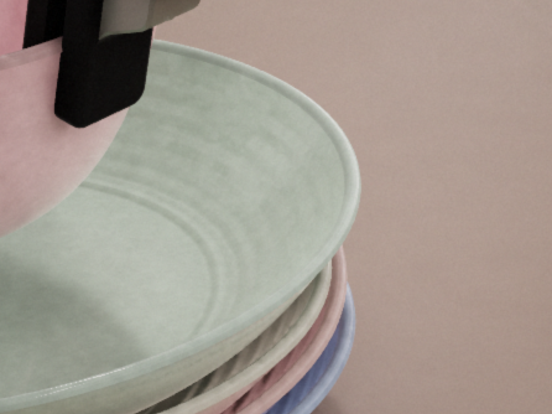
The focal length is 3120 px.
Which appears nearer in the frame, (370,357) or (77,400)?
(77,400)

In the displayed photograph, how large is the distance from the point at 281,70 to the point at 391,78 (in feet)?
0.110

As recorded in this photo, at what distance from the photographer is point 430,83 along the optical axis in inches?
35.34

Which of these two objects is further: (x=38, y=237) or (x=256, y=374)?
(x=38, y=237)

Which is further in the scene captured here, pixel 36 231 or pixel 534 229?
pixel 534 229

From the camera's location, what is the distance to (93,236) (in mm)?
726

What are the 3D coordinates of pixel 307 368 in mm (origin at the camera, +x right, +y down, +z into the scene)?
(7, 35, 666)

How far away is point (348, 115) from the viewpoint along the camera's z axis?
87.9cm

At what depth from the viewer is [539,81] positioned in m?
0.895

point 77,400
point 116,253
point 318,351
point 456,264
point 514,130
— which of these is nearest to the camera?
point 77,400

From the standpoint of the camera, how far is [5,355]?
2.214ft

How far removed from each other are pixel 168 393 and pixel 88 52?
0.239 feet

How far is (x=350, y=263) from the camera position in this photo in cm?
79.1

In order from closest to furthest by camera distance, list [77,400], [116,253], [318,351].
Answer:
[77,400], [318,351], [116,253]

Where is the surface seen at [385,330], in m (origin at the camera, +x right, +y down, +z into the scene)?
(0.027, 0.030, 0.756)

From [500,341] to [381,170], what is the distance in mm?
107

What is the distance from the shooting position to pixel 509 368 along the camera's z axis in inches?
28.94

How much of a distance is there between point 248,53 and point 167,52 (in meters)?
0.163

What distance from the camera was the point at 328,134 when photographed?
0.713 meters

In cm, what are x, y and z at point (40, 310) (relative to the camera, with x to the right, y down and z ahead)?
(-5.2, 2.3, 69.2)

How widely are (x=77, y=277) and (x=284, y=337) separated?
6.7cm

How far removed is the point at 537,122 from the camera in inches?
34.19

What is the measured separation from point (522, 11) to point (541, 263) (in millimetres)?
176
